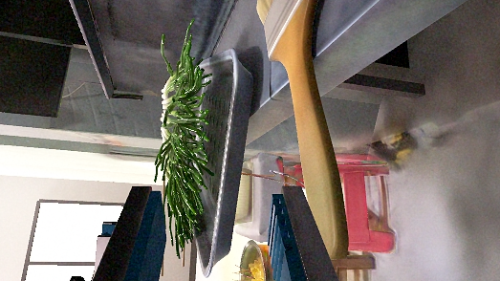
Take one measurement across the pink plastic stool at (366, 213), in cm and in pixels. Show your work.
True span ≈ 29.9 cm
Edge pixels: (363, 163), (370, 252)
Apparent span = √((370 − 363)² + (252 − 163)²) = 89 px
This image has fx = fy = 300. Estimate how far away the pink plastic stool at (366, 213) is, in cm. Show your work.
Distance from the camera = focal length × true span / apparent span = 300 × 29.9 / 89 = 100.8 cm
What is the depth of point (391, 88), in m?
0.954
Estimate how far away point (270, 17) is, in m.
0.199
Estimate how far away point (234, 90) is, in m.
0.229
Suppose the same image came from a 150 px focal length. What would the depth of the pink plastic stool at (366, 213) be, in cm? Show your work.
Distance from the camera = focal length × true span / apparent span = 150 × 29.9 / 89 = 50.4 cm
